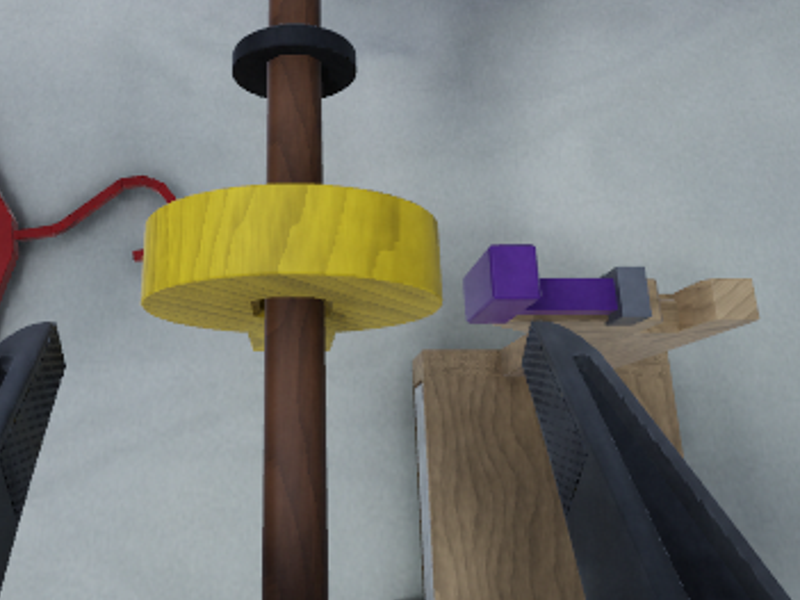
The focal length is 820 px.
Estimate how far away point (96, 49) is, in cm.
47.0
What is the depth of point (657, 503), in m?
0.098
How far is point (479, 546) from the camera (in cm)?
34.1
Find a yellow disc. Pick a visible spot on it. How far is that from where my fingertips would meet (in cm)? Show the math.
Where the fingertips would meet: pixel (296, 349), depth ≈ 12.6 cm
Yellow disc: pixel (210, 272), depth ≈ 12.2 cm
Ahead = object depth − fingertip depth = 12.2 − 12.6 = -0.4 cm
Right of the fingertips ≈ -1.3 cm
Down from the fingertips ≈ -1.2 cm
Distance = √(ahead² + right² + down²) = √((-0.4)² + (-1.3)² + (-1.2)²) = 1.8 cm
